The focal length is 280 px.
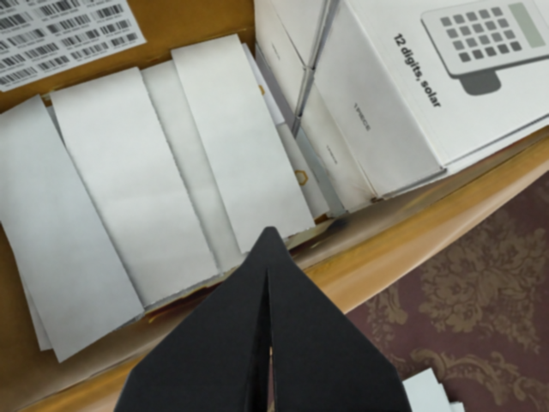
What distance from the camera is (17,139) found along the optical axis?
0.950 feet

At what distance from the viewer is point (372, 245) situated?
187 millimetres

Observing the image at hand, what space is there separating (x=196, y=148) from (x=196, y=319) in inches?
10.86

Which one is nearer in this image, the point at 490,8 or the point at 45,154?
the point at 490,8

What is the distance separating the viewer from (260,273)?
7.3 cm

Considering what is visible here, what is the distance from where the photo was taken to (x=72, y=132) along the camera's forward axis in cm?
29.4

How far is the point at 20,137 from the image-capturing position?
29.0cm

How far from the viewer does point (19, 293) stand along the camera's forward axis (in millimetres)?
270

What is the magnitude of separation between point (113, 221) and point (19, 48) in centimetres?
17.6

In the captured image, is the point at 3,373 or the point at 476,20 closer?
the point at 476,20

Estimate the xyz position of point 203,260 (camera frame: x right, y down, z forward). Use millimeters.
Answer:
(-70, 54, 274)

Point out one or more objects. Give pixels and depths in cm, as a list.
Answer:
- white insert (101, 301): 25.7 cm
- white box (287, 75): 30.3 cm

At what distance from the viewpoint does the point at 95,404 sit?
16.8cm

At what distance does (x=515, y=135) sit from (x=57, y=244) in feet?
1.231

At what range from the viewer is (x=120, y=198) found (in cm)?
28.2

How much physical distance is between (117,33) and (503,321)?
62.1cm

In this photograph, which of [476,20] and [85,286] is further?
[85,286]

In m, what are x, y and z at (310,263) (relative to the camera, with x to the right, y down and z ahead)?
(0.025, 0.041, 0.197)
